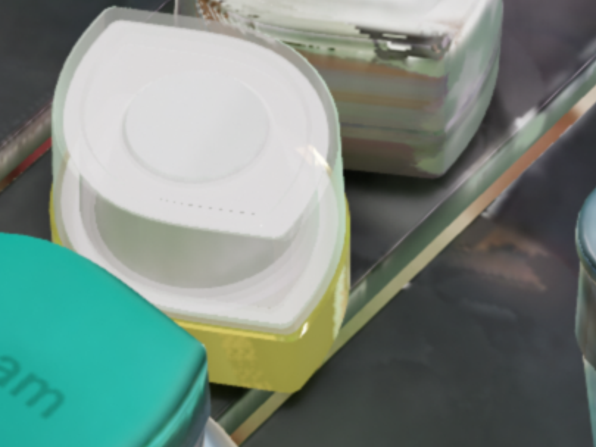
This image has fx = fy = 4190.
Question: distance from camera to the yellow container at pixel <242, 362>?
A. 16.3 centimeters B. 8.1 centimeters C. 33.0 centimeters D. 66.8 centimeters
Answer: D

Question: Could you estimate how far the spot at pixel <496, 112> is from the camera?
A. 39.1 centimeters B. 129.0 centimeters C. 21.6 centimeters D. 71.1 centimeters
Answer: D

Question: distance from camera to the spot at pixel <356, 271>?
A. 28.1 centimeters B. 107.9 centimeters C. 68.9 centimeters D. 44.0 centimeters
Answer: C

Question: How far off is the yellow container at pixel <242, 362> from the spot at pixel <492, 263>?
A. 11.6 centimeters B. 7.5 centimeters C. 17.8 centimeters D. 4.9 centimeters
Answer: D

Question: Please compute the straight-line distance between the spot at pixel <350, 152> and the spot at pixel <348, 294>.
A. 2.8 centimeters B. 4.7 centimeters
Answer: A

Question: How far off is the spot at pixel <496, 287> from whoever took this picture?
A. 68.7 centimeters B. 97.0 centimeters C. 136.9 centimeters
Answer: A

Question: Give me the range from the camera to the spot at pixel <492, 263>.
A. 14.5 centimeters B. 31.6 centimeters C. 69.0 centimeters
Answer: C

